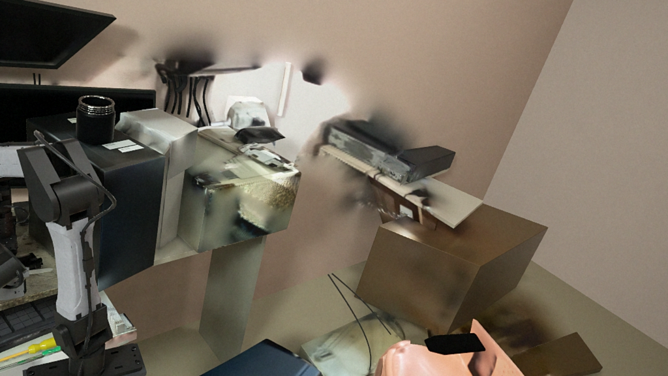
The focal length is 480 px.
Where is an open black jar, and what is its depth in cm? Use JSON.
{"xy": [93, 130], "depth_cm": 106.8}
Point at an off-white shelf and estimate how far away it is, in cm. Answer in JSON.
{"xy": [451, 209], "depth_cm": 240.0}
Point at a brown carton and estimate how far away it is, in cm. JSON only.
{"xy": [455, 259], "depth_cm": 238.1}
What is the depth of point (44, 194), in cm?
76.3
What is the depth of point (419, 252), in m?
2.429
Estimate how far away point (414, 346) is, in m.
1.832
